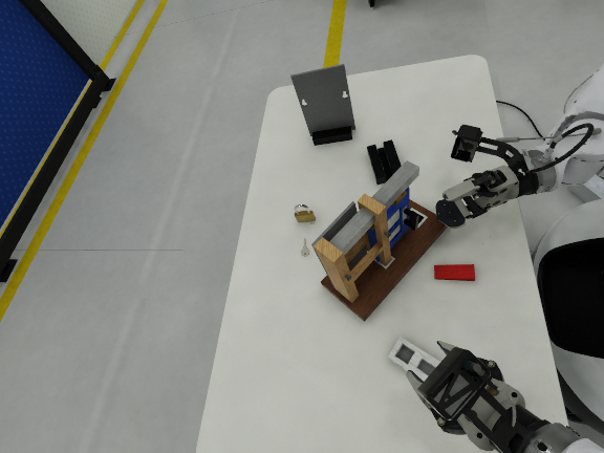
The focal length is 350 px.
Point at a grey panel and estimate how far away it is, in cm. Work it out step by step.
Location: (313, 88)
Edges: (301, 106), (350, 96)
Span in the image = sqrt((350 - 301)^2 + (106 - 96)^2) = 50 px
True span: about 11.8 cm
Distance from the camera = focal length * true span / span in the image = 350 * 11.8 / 50 = 82.6 cm
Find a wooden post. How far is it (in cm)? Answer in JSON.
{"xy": [373, 207], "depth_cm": 52.8}
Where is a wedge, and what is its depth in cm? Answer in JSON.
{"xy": [466, 270], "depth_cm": 64.5}
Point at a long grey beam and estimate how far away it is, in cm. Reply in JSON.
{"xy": [404, 172], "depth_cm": 55.4}
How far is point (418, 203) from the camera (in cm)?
75.1
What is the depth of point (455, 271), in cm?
65.2
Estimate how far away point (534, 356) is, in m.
0.563
